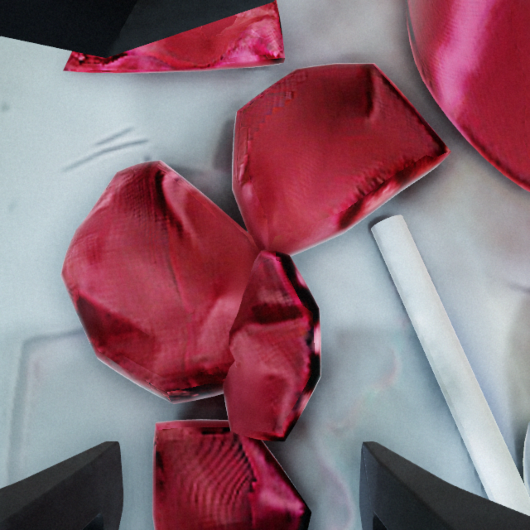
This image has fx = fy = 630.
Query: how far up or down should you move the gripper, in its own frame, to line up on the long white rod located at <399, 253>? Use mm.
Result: 36 millimetres up
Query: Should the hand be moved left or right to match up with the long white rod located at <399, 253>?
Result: right
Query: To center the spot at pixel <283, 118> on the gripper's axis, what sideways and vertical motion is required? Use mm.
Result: 9 millimetres right, then 65 millimetres up
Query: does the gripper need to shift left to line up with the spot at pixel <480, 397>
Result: no
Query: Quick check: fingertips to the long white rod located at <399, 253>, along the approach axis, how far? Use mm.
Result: 28 millimetres
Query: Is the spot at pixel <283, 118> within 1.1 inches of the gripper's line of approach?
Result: no
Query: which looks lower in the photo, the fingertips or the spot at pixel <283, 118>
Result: the fingertips
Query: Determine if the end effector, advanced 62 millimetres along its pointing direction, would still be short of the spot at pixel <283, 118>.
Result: no
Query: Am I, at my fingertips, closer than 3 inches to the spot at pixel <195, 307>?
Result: yes
